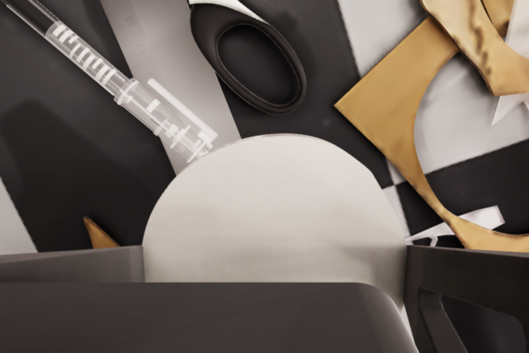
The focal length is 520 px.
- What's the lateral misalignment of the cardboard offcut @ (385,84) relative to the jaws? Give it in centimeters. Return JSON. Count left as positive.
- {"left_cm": -4.2}
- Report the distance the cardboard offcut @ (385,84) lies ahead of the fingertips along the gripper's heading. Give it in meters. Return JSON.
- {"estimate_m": 0.060}
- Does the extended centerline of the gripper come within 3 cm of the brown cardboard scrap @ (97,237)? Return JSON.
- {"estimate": false}
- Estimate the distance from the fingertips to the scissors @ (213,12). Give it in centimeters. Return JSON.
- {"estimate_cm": 8.9}
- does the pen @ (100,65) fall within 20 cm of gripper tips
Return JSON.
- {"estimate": true}
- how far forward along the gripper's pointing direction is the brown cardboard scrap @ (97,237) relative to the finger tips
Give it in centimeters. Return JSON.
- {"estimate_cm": 5.6}
